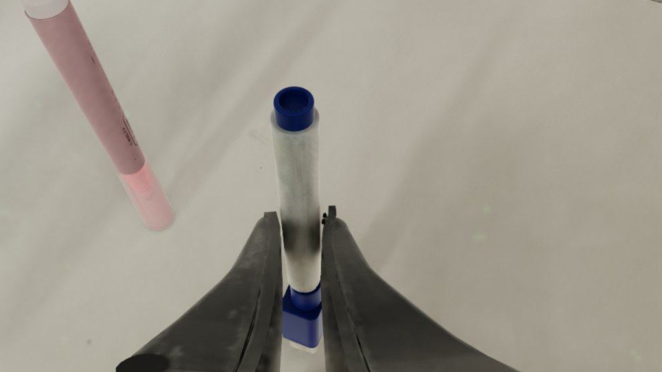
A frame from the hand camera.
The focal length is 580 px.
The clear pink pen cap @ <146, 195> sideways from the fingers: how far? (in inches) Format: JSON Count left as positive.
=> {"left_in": 2.4}
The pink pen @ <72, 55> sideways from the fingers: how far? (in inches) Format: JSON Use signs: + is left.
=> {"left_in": 2.5}
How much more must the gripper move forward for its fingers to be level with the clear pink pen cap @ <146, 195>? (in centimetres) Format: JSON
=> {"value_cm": 5.2}
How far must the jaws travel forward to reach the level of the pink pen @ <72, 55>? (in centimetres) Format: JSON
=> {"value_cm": 4.9}
